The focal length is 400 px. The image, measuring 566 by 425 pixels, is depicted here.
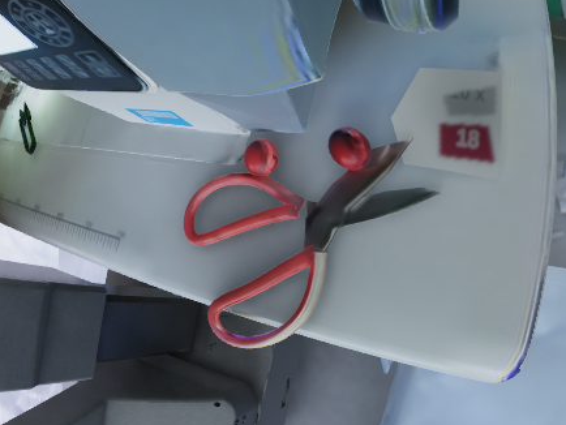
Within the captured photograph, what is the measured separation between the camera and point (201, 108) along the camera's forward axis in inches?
10.79

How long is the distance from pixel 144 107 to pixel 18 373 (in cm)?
39.0

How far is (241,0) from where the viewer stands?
0.134 m

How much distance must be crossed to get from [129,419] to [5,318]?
0.350 meters

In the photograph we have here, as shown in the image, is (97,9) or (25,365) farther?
(25,365)

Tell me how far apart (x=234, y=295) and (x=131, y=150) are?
0.598 feet

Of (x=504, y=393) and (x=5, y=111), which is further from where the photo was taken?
(x=5, y=111)

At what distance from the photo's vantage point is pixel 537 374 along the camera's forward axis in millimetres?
375

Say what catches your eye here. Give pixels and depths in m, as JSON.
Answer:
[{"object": "red handled scissors", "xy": [347, 206], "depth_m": 0.273}, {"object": "red ball", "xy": [355, 149], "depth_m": 0.259}, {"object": "sewing machine", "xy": [85, 3], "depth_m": 0.146}, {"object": "printed card", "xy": [432, 108], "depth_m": 0.266}]

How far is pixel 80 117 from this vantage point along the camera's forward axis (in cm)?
41.0

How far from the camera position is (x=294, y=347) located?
2.940 feet

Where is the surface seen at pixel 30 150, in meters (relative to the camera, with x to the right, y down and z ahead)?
(-0.312, -0.076, 0.429)

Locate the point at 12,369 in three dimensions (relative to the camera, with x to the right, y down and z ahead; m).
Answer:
(-0.339, 0.205, 0.406)

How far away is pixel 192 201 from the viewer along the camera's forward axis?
31.5 cm

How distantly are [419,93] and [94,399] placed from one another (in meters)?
0.702

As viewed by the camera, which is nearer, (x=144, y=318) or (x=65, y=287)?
(x=65, y=287)

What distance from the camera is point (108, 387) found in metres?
0.664

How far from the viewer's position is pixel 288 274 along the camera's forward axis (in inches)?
10.87
